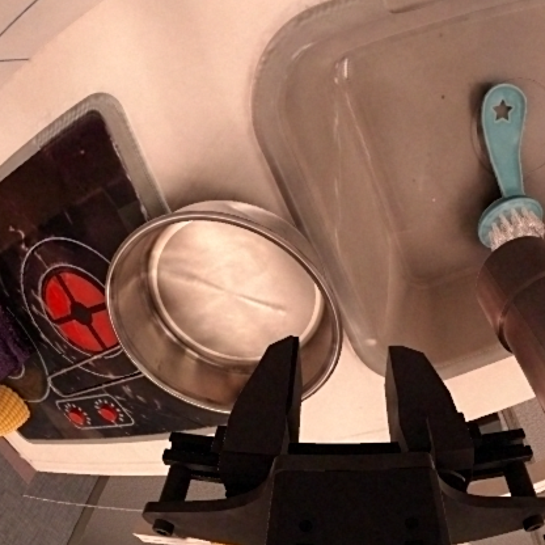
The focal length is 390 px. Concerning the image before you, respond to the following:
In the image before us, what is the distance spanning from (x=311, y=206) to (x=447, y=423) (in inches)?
3.80

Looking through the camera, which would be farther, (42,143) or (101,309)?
(101,309)

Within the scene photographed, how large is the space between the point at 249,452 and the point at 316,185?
106mm

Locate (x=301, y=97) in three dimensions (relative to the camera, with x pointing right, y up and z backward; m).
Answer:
(0.011, 0.074, -0.154)

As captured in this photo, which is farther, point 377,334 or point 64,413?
point 64,413

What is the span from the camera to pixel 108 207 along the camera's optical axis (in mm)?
170

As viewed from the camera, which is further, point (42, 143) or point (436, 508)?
point (42, 143)

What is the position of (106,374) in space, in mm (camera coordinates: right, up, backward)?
(-104, -64, -225)

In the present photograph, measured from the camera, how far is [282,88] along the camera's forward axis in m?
0.134

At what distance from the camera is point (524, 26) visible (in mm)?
151

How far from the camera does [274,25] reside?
0.126 m

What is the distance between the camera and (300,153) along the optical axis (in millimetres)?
148

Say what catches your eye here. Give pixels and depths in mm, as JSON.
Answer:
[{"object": "silver metal pot", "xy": [186, 325], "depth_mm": 192}, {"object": "toy corn", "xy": [3, 402], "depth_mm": 252}, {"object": "teal brush", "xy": [516, 218], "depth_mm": 177}]

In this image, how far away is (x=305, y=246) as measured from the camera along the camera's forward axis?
5.85 inches

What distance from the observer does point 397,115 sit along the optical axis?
0.191m

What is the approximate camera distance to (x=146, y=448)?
0.266m

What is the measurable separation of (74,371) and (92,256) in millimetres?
96

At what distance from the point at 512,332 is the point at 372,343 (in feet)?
0.385
